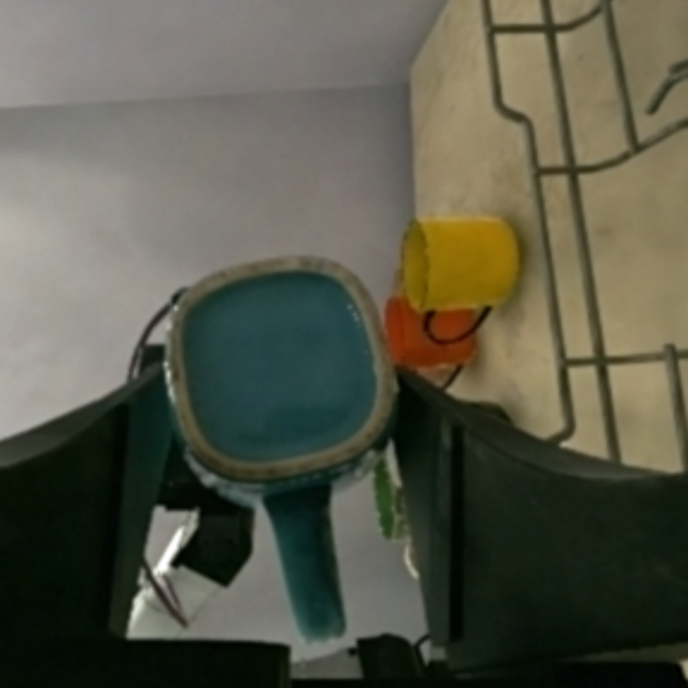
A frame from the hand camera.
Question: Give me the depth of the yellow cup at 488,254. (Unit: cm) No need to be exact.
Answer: 42 centimetres

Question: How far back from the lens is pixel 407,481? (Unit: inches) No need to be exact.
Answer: 5 inches

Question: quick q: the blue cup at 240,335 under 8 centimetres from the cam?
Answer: No

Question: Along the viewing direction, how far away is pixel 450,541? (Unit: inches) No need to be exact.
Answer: 4 inches

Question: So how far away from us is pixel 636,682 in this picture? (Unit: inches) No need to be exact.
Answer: 3 inches

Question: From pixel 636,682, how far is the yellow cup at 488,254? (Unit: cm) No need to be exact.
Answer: 38 centimetres

